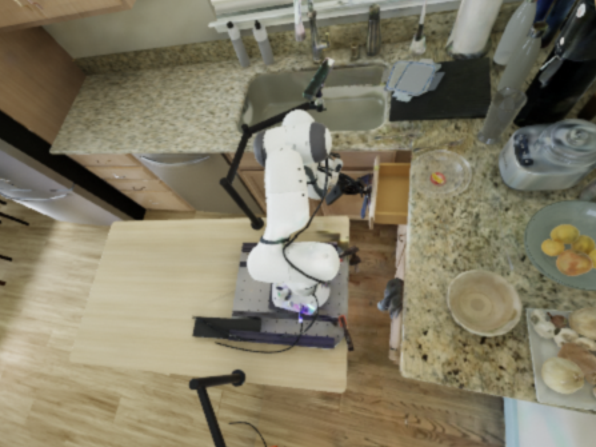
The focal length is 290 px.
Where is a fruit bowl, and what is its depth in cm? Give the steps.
Position in the image: (580, 216)
Endpoints: (585, 200), (585, 290)
Size in the image = 290 - 200 = 90 px
True size: about 28.5 cm
Depth = focal length * true size / size in the image = 290 * 28.5 / 90 = 91.8 cm
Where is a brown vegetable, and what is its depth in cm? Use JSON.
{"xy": [591, 364], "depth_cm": 80.9}
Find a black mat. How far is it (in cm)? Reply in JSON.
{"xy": [466, 90], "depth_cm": 123.8}
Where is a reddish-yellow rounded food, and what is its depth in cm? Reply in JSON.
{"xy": [576, 264], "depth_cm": 87.7}
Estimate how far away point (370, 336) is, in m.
1.87
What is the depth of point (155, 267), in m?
1.37
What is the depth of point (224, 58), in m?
1.68
